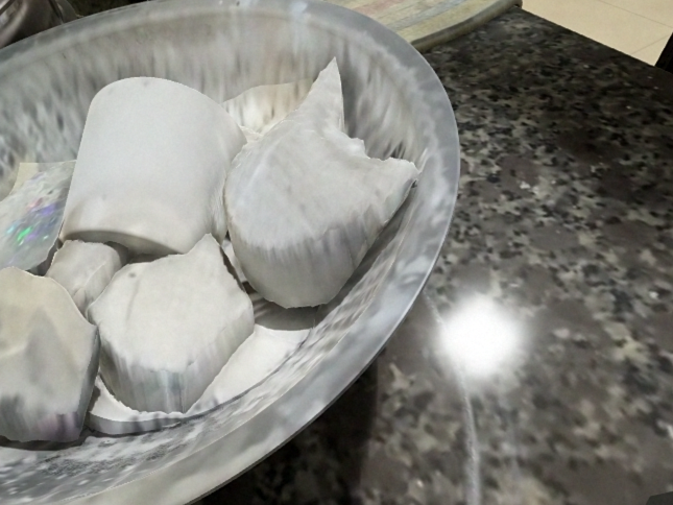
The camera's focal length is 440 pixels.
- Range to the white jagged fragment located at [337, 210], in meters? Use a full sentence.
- The white jagged fragment located at [337, 210] has a depth from the camera of 0.103 m.
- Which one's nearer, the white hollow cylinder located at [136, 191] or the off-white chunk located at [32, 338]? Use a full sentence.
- Comparing the white hollow cylinder located at [136, 191] with the off-white chunk located at [32, 338], the nearer to the camera is the off-white chunk.
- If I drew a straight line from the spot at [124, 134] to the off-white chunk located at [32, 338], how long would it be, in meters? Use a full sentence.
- As the crow flies, the spot at [124, 134] to the off-white chunk located at [32, 338] is 0.058 m.
